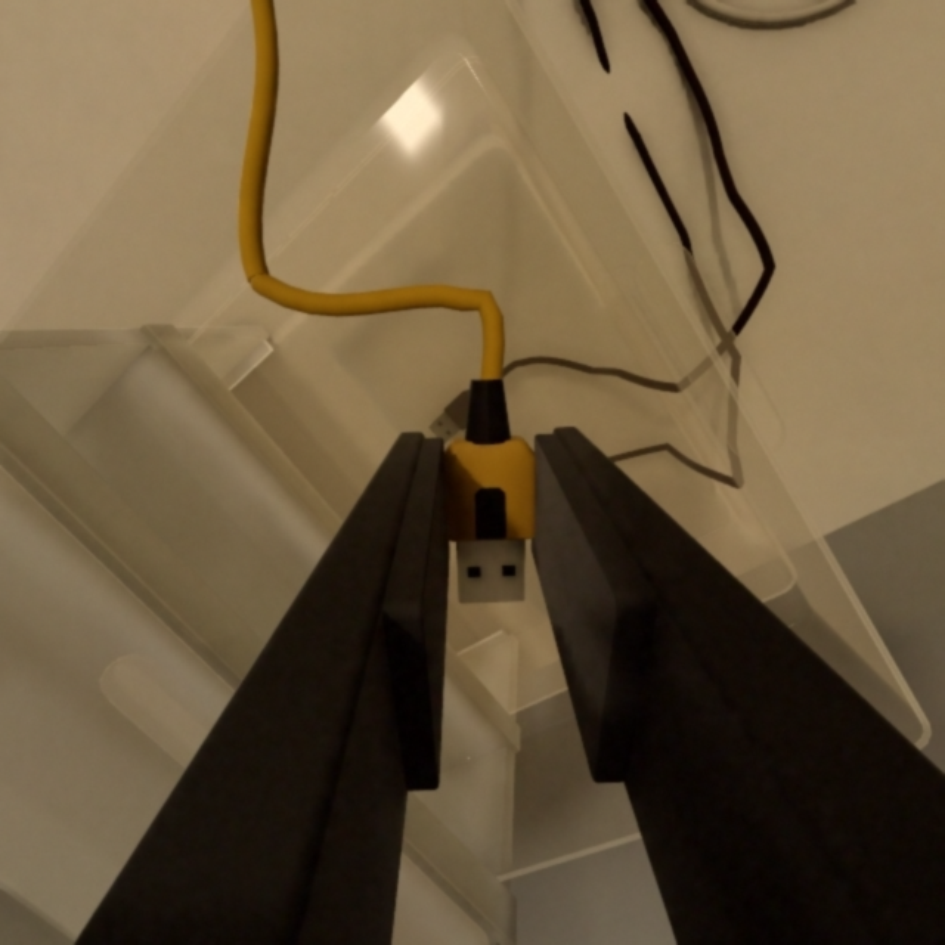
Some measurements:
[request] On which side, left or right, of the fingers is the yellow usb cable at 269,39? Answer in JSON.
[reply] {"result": "left"}
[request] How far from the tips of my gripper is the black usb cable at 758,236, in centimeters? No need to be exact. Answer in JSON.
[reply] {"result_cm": 15}
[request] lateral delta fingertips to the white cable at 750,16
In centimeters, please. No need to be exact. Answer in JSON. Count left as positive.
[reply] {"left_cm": -10}
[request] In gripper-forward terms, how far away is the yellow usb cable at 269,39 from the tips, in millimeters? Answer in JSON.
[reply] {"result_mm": 24}
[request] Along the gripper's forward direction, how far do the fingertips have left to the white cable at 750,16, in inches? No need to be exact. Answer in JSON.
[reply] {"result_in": 6}
